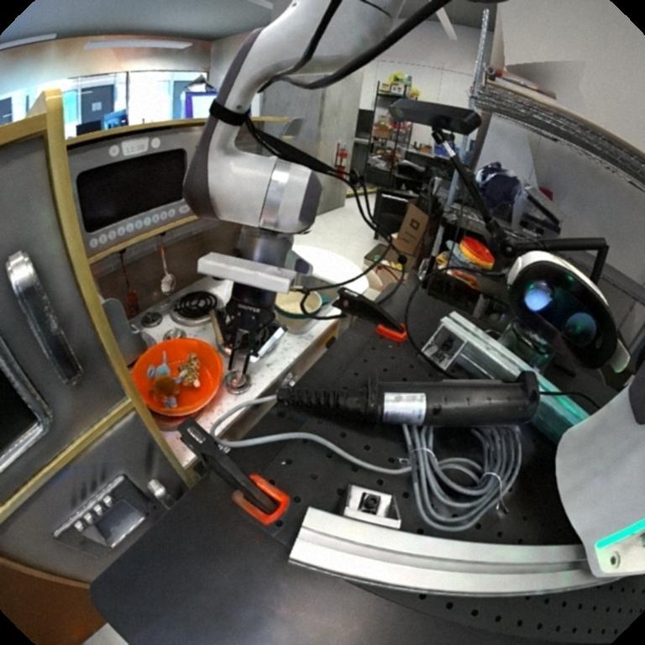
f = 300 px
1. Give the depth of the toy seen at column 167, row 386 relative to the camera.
0.412 meters.
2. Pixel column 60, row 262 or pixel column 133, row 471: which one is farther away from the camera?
Pixel column 133, row 471.
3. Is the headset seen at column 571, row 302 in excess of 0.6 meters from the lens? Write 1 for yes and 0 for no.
0
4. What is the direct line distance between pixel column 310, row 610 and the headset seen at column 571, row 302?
0.454 meters.
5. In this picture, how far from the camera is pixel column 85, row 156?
0.262 meters.
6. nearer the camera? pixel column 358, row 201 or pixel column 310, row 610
Pixel column 310, row 610.
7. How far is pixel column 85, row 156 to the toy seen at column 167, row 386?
0.361 meters.
